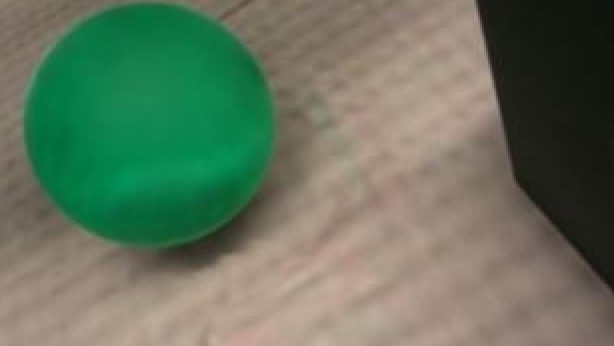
In terms of depth, which comes first from the camera: the point at [559, 125] or the point at [215, 31]?
the point at [559, 125]
Which one is more in the foreground, the green ball at [119, 111] or the point at [559, 13]?
the point at [559, 13]
In the actual world, the green ball at [119, 111] is how far from the point at [215, 31] (centimetres)? Roughly is fine.
roughly 3cm
How far into the scene is the point at [511, 59], counting from the camera (centimetres)? Roughly is fine.
roughly 11cm
